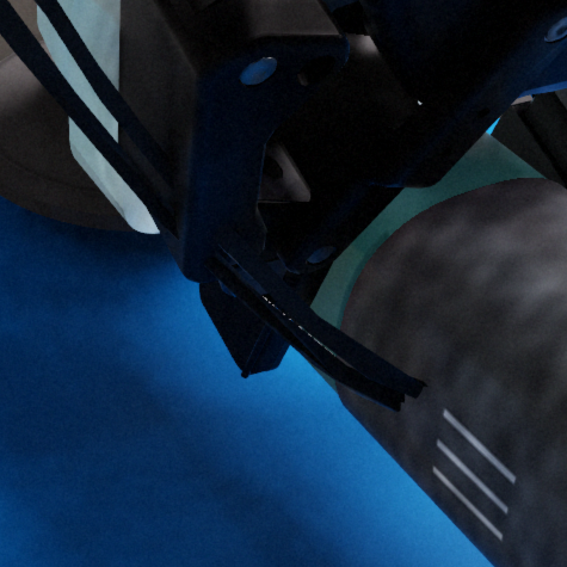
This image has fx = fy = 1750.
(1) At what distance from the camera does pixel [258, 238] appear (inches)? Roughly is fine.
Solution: Approximately 11 inches.
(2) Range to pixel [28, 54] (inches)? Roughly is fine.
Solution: Approximately 10 inches.
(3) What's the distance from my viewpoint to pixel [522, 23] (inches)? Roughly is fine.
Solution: Approximately 10 inches.
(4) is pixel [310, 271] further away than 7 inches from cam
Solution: Yes.
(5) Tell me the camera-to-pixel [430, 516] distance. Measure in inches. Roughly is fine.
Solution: Approximately 13 inches.
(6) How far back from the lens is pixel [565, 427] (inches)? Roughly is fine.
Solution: Approximately 10 inches.
